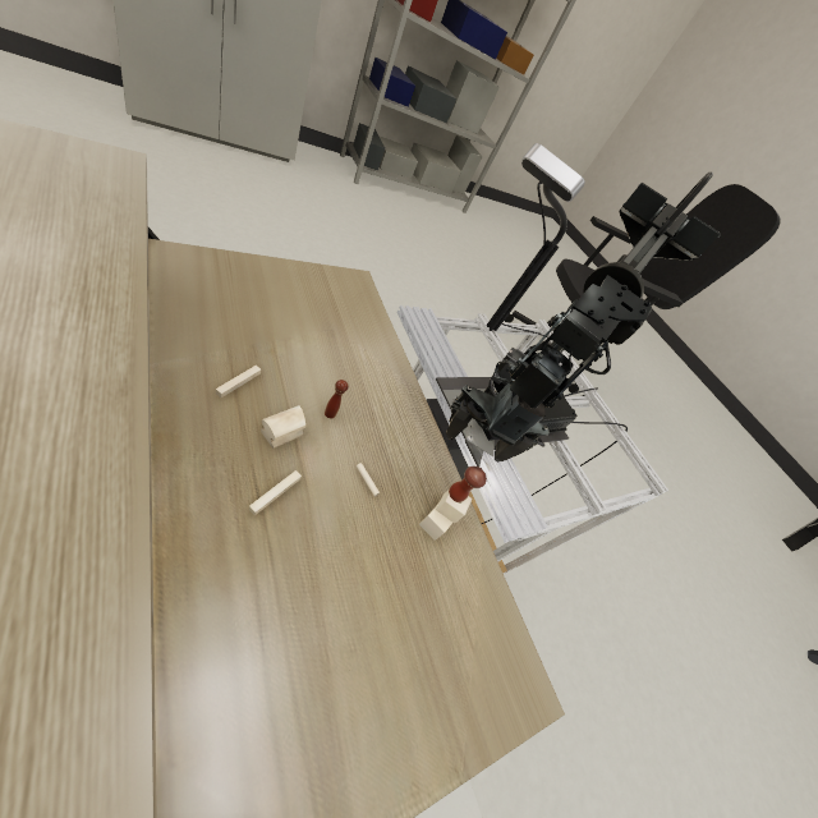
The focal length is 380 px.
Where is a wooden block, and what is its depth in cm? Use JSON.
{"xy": [277, 424], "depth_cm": 48.1}
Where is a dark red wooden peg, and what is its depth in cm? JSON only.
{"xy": [473, 477], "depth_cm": 44.6}
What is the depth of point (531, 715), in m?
0.424
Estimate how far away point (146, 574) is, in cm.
25.6
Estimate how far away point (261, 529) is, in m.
0.429
